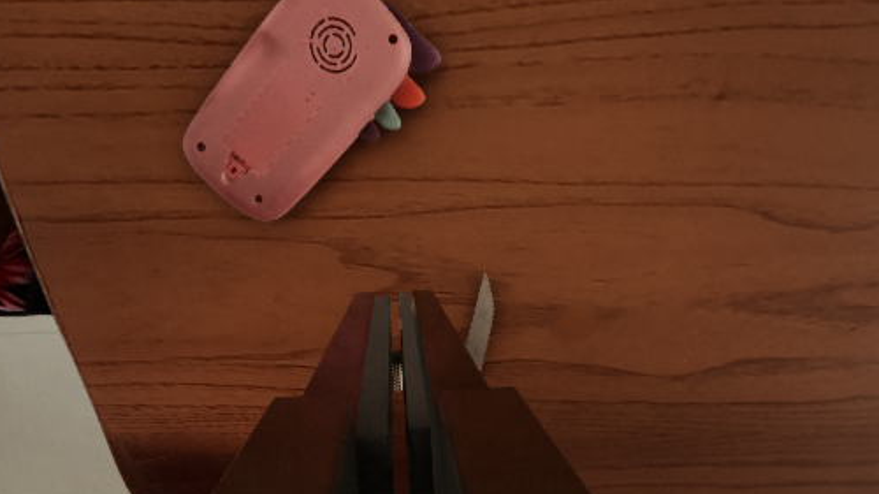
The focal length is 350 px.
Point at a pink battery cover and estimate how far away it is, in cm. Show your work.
Location: (280, 111)
Opposite edges: (226, 175), (308, 77)
Size in pixels = √((308 - 226)² + (175 - 77)²) = 128 px
True size ≈ 6.6 cm
Distance from the camera = focal length × true size / size in pixels = 350 × 6.6 / 128 = 18.0 cm
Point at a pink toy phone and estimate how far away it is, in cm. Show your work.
Location: (384, 46)
Opposite edges: (218, 191), (391, 4)
Size in pixels = √((391 - 218)² + (191 - 4)²) = 255 px
True size ≈ 12.9 cm
Distance from the camera = focal length × true size / size in pixels = 350 × 12.9 / 255 = 17.7 cm
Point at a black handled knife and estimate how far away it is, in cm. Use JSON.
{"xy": [480, 317], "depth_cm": 23.5}
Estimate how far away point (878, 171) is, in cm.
21.7
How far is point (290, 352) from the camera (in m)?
0.24
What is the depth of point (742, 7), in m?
0.19
